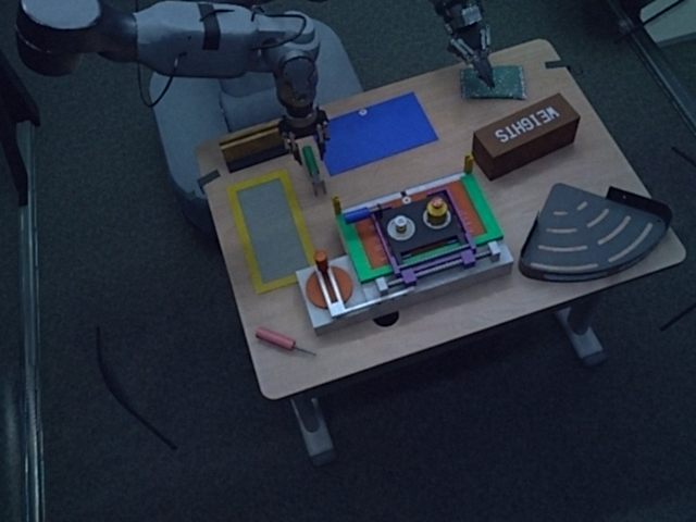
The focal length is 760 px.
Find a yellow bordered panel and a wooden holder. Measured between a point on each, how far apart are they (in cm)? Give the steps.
Yellow bordered panel: at (272, 226), depth ≈ 146.3 cm
Wooden holder: at (264, 144), depth ≈ 154.1 cm
Offset across the image ≈ 17.4 cm
Depth offset = 154.1 - 146.3 = 7.8 cm
Straight-line distance = sqrt(offset across the image^2 + depth offset^2) = sqrt(17.4^2 + 7.8^2) = 19.1 cm
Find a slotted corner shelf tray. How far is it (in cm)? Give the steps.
Position in the image: (656, 214)
Edge pixels: (529, 231), (662, 239)
Size in pixels = sqrt((662 - 529)^2 + (239 - 231)^2) = 133 px
True size ≈ 22.9 cm
Depth = focal length * true size / size in pixels = 760 * 22.9 / 133 = 130.9 cm
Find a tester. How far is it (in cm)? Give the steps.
Position in the image: (375, 293)
Edge pixels: (296, 276), (492, 212)
Size in pixels = sqrt((492 - 296)^2 + (276 - 212)^2) = 206 px
True size ≈ 37.0 cm
Depth = focal length * true size / size in pixels = 760 * 37.0 / 206 = 136.5 cm
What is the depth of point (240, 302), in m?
1.39
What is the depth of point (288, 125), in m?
1.36
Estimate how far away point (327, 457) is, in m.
1.78
